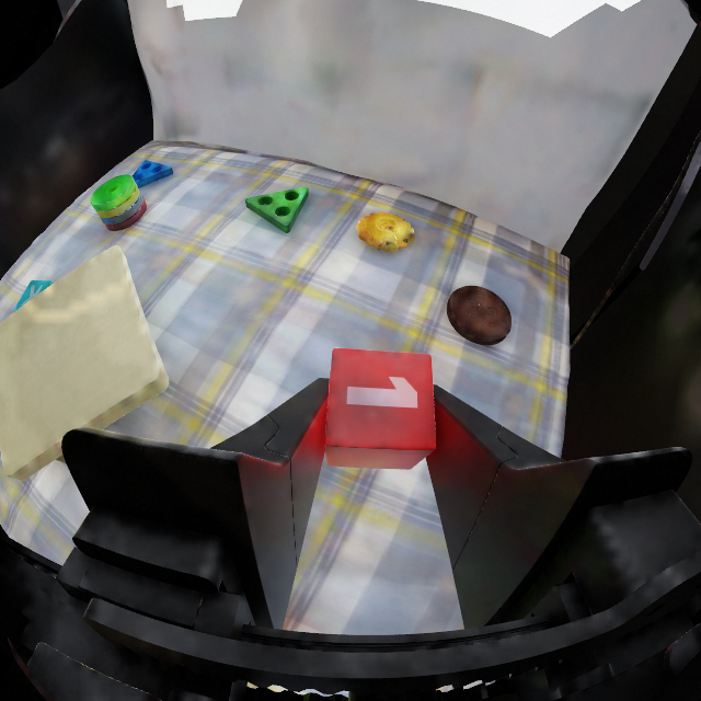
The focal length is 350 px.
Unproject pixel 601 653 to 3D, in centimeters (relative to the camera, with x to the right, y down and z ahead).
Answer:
(3.8, 4.5, 2.8)

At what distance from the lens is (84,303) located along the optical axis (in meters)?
0.153

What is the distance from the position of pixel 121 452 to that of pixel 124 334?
13.8 centimetres

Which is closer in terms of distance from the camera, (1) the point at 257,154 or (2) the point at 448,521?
(2) the point at 448,521

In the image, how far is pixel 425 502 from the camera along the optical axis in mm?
162

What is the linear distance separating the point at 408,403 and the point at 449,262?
0.591 ft

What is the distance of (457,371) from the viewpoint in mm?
200

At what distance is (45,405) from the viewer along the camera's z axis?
0.123 m

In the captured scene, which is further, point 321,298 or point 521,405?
point 321,298

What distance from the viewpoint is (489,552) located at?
59mm

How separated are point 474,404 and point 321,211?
0.614ft

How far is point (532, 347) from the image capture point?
21.2cm

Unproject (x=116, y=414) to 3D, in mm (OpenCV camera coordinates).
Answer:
(-107, 29, 133)

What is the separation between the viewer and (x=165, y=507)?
3.9cm

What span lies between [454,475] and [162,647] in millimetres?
72

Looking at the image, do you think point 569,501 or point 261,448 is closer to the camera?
point 569,501

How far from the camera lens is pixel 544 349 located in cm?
21.1
